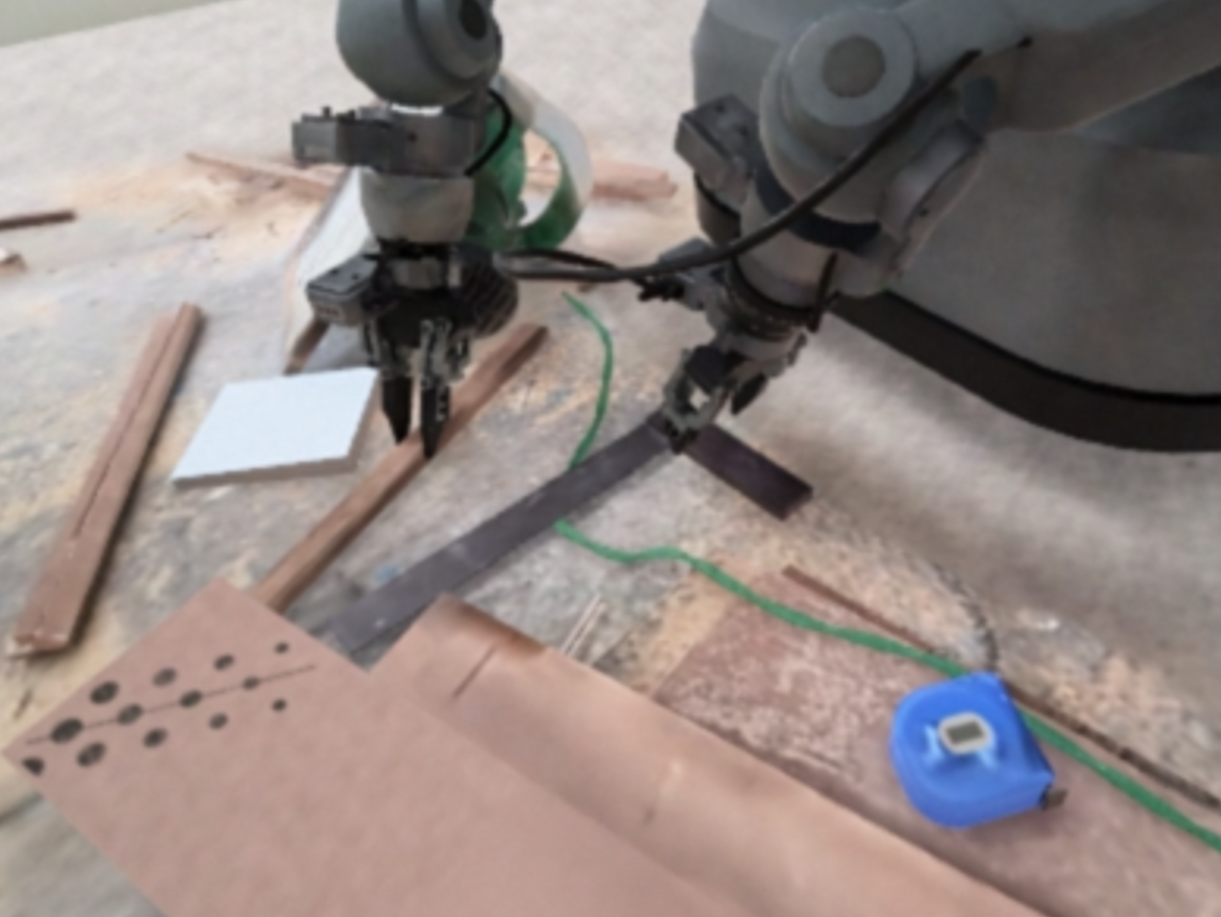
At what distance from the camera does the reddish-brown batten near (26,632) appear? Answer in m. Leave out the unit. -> 0.551
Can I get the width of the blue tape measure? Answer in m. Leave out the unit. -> 0.068
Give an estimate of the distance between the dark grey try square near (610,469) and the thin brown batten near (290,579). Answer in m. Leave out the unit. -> 0.230
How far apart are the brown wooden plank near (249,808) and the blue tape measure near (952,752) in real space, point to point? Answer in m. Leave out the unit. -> 0.317
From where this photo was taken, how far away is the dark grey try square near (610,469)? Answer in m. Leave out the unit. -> 0.645
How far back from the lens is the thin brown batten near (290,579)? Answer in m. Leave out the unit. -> 0.572
